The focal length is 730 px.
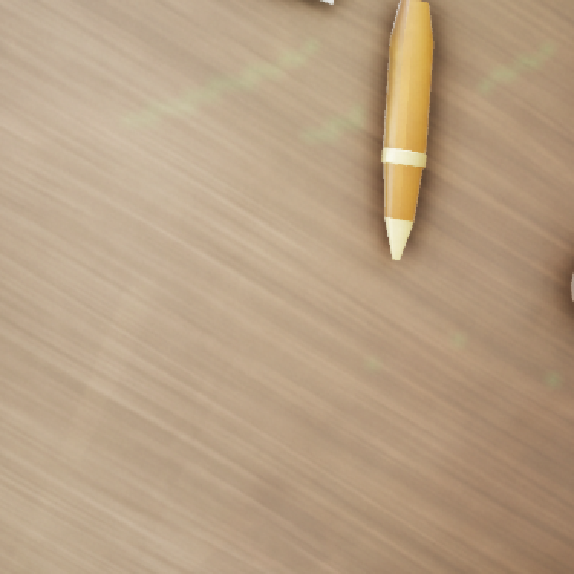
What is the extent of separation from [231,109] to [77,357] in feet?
0.409

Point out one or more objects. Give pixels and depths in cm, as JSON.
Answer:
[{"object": "wooden pen", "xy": [417, 78], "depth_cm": 28.5}]

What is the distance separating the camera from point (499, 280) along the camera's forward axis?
12.17 inches

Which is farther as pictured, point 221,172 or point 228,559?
point 228,559

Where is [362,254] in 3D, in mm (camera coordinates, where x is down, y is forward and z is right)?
(-14, 307, 31)

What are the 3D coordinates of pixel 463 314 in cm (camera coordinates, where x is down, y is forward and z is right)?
(1.2, 31.1, 7.4)

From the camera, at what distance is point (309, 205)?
303 millimetres

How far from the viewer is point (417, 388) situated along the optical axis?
31.5 cm

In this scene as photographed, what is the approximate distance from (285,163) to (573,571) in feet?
0.713

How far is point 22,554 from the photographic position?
12.72 inches

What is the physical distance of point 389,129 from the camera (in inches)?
11.40

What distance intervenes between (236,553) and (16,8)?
0.823 ft

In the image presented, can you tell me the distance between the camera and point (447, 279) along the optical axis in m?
0.309

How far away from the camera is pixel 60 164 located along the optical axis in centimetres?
29.9

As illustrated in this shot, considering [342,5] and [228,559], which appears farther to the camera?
[228,559]

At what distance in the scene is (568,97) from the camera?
299 mm

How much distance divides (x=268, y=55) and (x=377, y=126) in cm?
5.3
